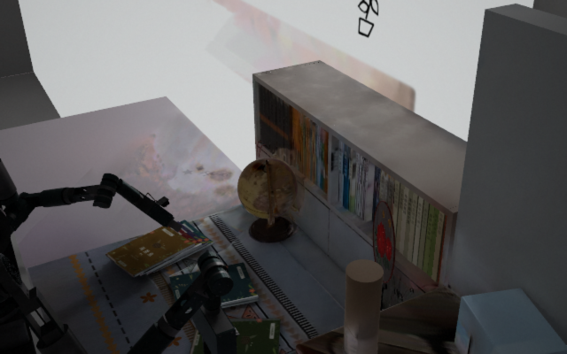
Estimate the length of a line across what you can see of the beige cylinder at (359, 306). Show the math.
Physical size ≈ 6.9 cm
Endpoints: (344, 306), (380, 307)
Size in pixels = √((380 − 344)² + (307 − 306)²) = 36 px
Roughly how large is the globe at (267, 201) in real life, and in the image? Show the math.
Physical size ≈ 28.2 cm
Endpoints: (267, 157), (267, 242)
Size in pixels = 242 − 157 = 85 px
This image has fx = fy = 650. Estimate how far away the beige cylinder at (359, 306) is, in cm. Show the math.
Distance = focal length × physical size ÷ size in pixels = 650 × 6.9 ÷ 36 = 124.6 cm
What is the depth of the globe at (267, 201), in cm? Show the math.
Distance = focal length × physical size ÷ size in pixels = 650 × 28.2 ÷ 85 = 215.6 cm
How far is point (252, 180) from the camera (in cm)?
202.8
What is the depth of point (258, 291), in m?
1.924
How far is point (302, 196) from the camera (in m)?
2.137
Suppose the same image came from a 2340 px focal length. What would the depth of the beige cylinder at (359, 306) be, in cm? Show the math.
Distance = focal length × physical size ÷ size in pixels = 2340 × 6.9 ÷ 36 = 448.5 cm
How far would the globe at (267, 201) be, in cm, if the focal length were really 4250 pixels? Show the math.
Distance = focal length × physical size ÷ size in pixels = 4250 × 28.2 ÷ 85 = 1410.0 cm
